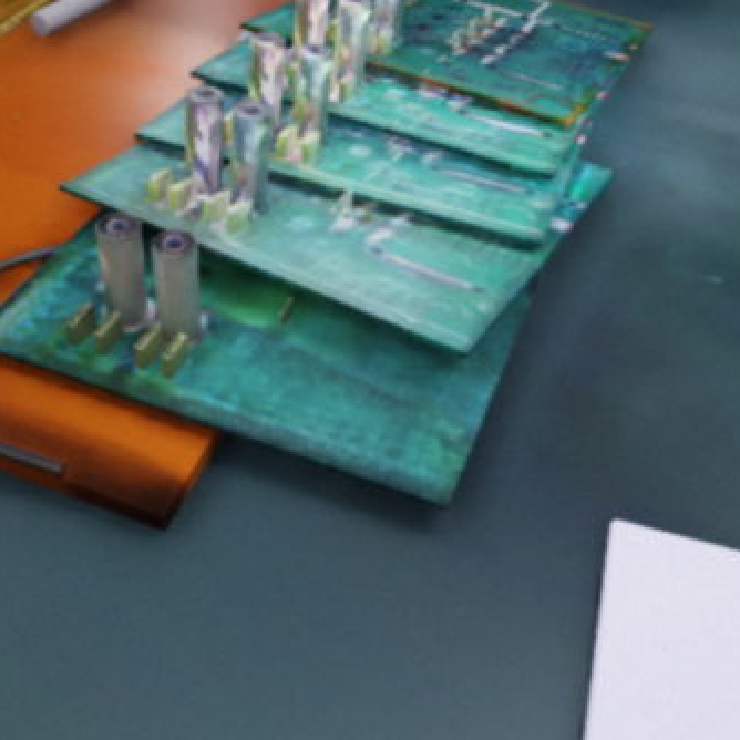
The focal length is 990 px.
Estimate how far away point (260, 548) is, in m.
0.221
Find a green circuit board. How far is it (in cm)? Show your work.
Pixel: (282, 238)
Opposite edges: (84, 172), (544, 263)
Span in the image = √((544 − 84)² + (263 − 172)²) = 469 px
True span ≈ 13.5 cm
Depth = focal length × true span / span in the image = 990 × 13.5 / 469 = 28.5 cm
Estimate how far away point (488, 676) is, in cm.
20.0
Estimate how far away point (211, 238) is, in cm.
26.7
